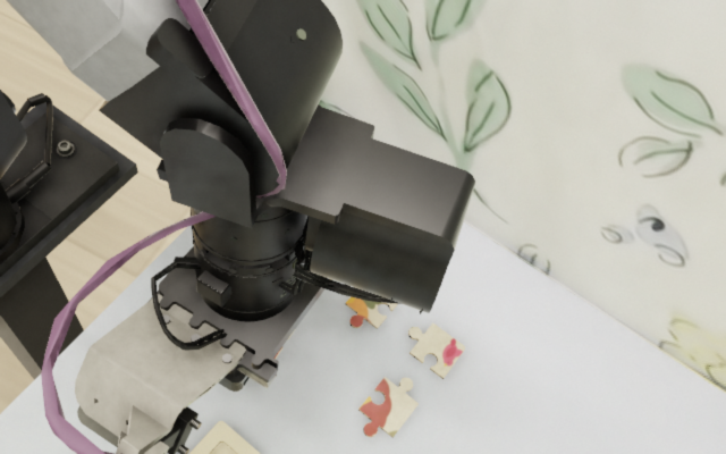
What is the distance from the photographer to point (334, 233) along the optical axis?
0.330m

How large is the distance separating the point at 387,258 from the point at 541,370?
0.267m

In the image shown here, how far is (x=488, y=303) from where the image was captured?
57.2 cm

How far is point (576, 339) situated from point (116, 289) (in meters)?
0.960

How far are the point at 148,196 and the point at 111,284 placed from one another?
18.5 cm

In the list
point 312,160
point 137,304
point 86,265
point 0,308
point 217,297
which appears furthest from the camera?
point 86,265

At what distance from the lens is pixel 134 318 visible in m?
0.399

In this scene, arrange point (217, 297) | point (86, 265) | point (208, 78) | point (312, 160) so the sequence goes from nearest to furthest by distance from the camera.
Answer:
1. point (208, 78)
2. point (312, 160)
3. point (217, 297)
4. point (86, 265)

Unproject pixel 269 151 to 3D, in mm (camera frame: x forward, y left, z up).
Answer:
(265, 33, 26)

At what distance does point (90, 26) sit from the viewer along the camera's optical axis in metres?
0.247

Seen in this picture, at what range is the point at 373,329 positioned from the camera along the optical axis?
1.805ft

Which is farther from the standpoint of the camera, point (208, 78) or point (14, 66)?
point (14, 66)

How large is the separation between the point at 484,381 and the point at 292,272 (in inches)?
8.36

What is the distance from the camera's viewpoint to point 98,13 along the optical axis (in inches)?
9.52

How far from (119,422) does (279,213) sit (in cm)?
13.7

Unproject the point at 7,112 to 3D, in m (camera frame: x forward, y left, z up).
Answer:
(0.439, 0.205, 0.066)

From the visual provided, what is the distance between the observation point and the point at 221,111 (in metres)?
0.259

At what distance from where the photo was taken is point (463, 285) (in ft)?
1.893

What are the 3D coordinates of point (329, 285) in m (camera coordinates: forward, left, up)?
(0.359, 0.016, -0.028)

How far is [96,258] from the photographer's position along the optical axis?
1349mm

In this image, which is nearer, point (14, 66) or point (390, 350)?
point (390, 350)

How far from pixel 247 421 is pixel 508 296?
0.214m
